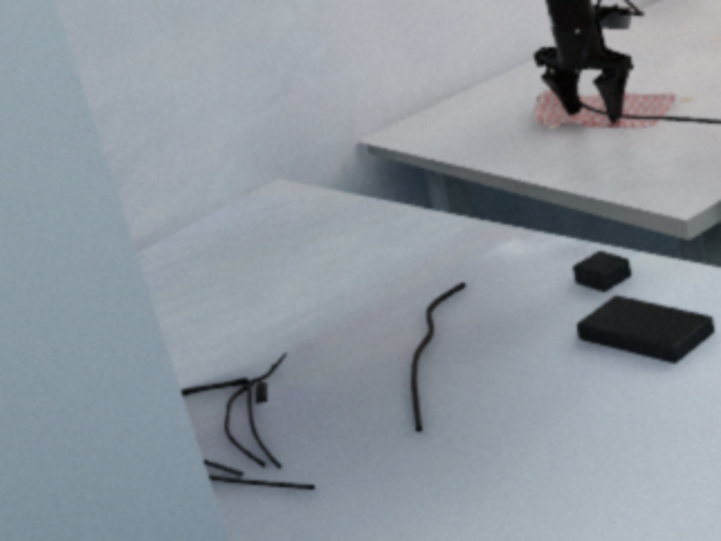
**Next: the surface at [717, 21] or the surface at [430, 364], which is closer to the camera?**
the surface at [430, 364]

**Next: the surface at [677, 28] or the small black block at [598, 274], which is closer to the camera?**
the small black block at [598, 274]

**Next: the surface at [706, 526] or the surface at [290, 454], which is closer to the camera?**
the surface at [706, 526]

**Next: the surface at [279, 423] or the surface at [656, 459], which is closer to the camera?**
the surface at [656, 459]

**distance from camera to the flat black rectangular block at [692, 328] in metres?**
about 1.32 metres

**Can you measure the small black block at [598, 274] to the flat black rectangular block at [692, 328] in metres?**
about 0.16 metres

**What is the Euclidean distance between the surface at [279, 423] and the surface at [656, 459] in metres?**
about 0.37 metres

